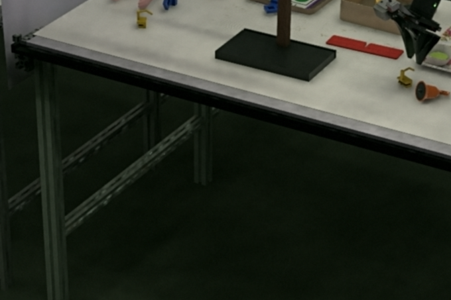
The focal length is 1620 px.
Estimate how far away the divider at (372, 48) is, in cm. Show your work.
Real span ≈ 18.4 cm
Endpoints: (328, 39), (401, 55)
Apparent span = √((401 - 328)² + (55 - 39)²) = 75 px
Depth = focal length · real span / apparent span = 1620 · 18.4 / 75 = 397.4 cm
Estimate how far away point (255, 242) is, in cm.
448.3
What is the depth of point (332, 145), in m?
4.983
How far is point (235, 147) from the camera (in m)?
4.944
